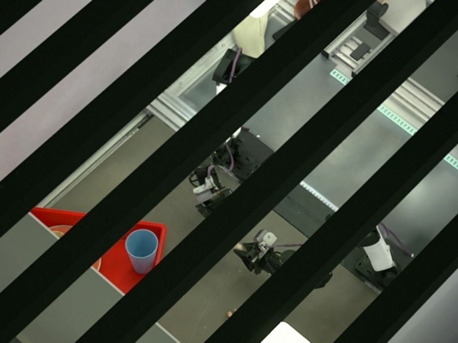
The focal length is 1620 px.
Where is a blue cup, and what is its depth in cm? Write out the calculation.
Position in the image: (144, 241)
Opposite edges: (125, 247), (155, 254)
Size in the image = √((155 − 125)² + (254 − 247)²) = 31 px
Physical size ≈ 8.4 cm
Distance = focal length × physical size / size in the image = 1620 × 8.4 / 31 = 439.0 cm
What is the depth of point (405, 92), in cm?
487.5
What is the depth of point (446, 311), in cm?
376.6
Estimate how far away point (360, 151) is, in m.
4.775
